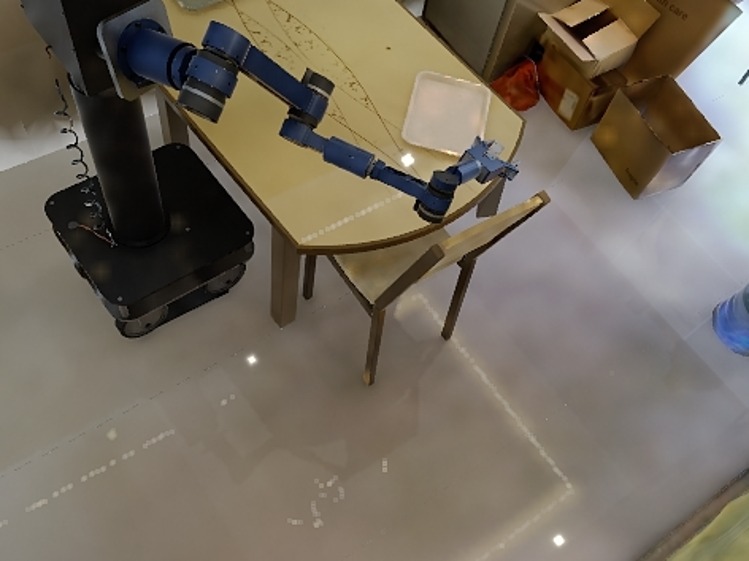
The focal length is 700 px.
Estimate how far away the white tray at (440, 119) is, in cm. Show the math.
Physical size ≈ 22.9 cm
Edges: (409, 105), (485, 123)
Size in pixels = √((485 − 409)² + (123 − 105)²) = 78 px
Distance = focal length × physical size ÷ size in pixels = 700 × 22.9 ÷ 78 = 205.5 cm
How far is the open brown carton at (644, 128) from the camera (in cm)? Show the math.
Physical size ≈ 50.3 cm
Edges: (616, 92), (686, 180)
Size in pixels = √((686 − 616)² + (180 − 92)²) = 112 px
Distance = focal length × physical size ÷ size in pixels = 700 × 50.3 ÷ 112 = 314.4 cm
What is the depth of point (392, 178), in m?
1.561
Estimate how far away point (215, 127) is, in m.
1.924
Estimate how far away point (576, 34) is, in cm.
298.7
